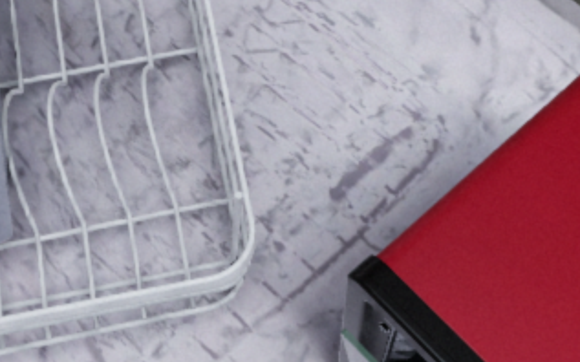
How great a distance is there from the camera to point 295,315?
0.523m

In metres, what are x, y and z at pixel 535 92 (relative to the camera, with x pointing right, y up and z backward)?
(0.166, 0.060, -0.581)

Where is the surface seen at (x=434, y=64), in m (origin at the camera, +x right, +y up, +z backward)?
(0.099, 0.079, -0.593)

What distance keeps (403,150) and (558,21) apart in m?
0.152

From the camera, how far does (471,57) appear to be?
0.594m

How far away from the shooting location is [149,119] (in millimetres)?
517

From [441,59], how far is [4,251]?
0.311 m

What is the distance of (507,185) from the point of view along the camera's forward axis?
0.345 m

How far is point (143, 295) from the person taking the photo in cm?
43.0

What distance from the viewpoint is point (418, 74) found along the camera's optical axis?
23.23 inches

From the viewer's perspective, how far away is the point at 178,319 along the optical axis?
52.5cm

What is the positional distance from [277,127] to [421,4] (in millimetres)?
139

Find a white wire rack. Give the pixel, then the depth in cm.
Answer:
(182,287), 43.1 cm

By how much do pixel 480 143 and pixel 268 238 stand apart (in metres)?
0.153

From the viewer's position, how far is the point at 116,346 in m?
0.520
